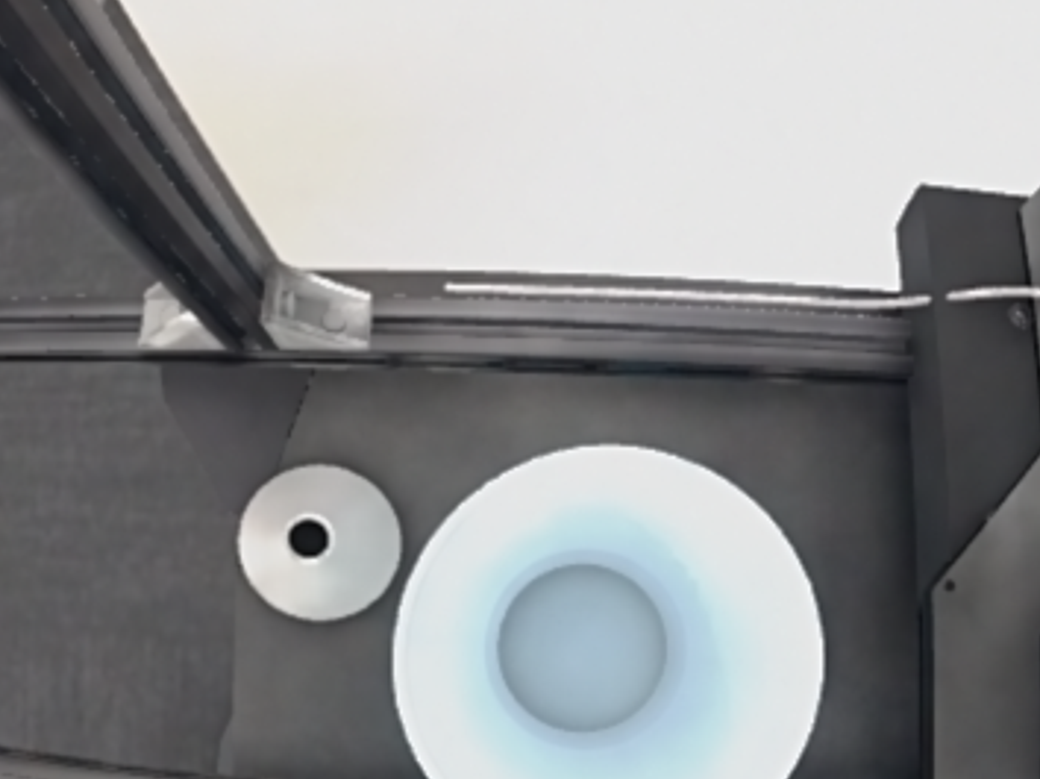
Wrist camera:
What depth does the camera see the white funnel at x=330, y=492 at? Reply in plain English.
The white funnel at x=330, y=492 appears at a camera distance of 30.6 centimetres.

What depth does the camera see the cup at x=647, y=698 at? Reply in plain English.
The cup at x=647, y=698 appears at a camera distance of 31.0 centimetres.

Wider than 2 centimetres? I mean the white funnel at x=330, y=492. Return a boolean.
true

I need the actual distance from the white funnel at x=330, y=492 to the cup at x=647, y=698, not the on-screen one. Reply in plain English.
The direct distance between the white funnel at x=330, y=492 and the cup at x=647, y=698 works out to 12.5 centimetres.

